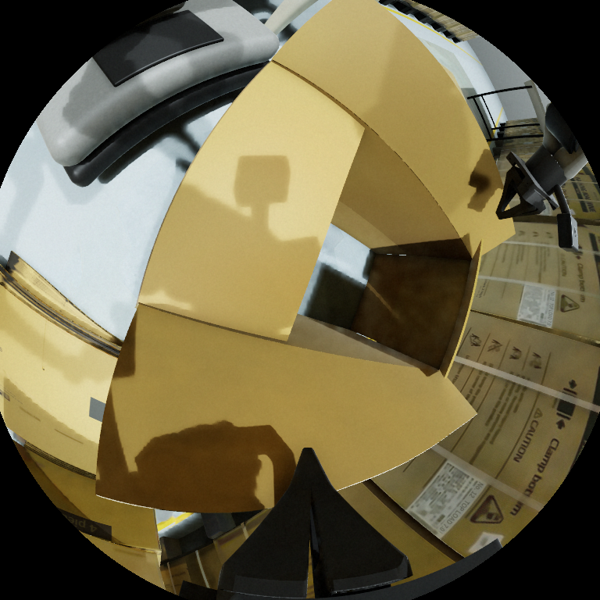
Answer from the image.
what is distance of the flat carton at pixel column 108, row 350 to the camera
about 33.7 centimetres
I need to know which of the brown cardboard box at pixel column 428, row 169 and pixel column 261, row 154 is farther from the camera.
the brown cardboard box at pixel column 428, row 169
What's the z-distance of pixel column 316, row 373 from the camera?
about 18.3 centimetres
which one is more distant pixel column 237, row 312 or pixel column 147, row 197
pixel column 147, row 197
What's the depth of pixel column 396, row 323 in this frame?
about 54.4 centimetres
how far away is pixel column 112, row 358 from the camera in this shot
about 33.5 centimetres
What's the distance to pixel column 492, row 305 from the camera position?
about 52.2 centimetres
